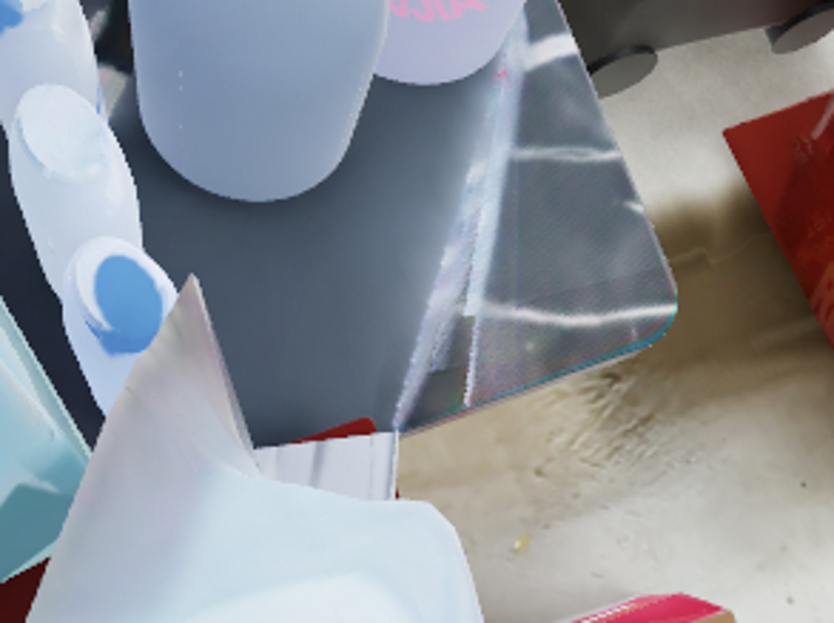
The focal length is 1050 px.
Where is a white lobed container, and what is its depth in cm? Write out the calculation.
Location: (86, 180)
Edge pixels: (20, 202), (127, 163)
Apparent span = sqrt((127 - 20)^2 + (202 - 163)^2) = 114 px
Physical span: about 2.7 cm
Depth = focal length * physical span / apparent span = 1050 * 2.7 / 114 = 24.9 cm
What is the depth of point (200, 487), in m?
0.178
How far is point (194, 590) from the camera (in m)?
0.169
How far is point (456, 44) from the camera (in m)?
0.345
